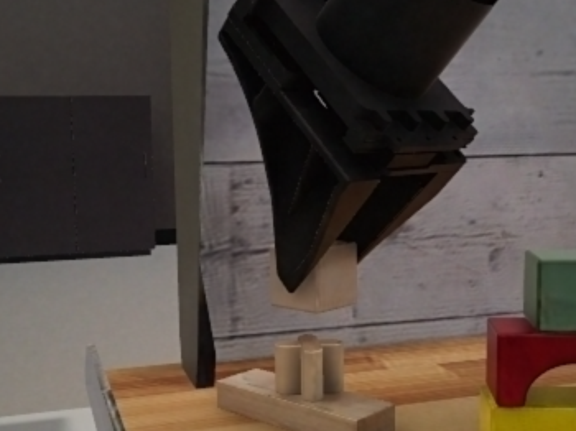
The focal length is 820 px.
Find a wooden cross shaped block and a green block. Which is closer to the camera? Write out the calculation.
Wooden cross shaped block: pixel (311, 375), depth ~ 37.3 cm
Green block: pixel (570, 291), depth ~ 31.3 cm
Compare the depths: 31.3 < 37.3
Closer to the camera: green block
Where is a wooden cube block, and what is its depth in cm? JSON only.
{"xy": [328, 288], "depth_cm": 37.4}
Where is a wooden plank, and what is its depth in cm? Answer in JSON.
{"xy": [315, 420], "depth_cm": 36.8}
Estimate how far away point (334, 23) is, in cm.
32.8
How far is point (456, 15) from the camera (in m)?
0.310
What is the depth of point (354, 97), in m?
0.314
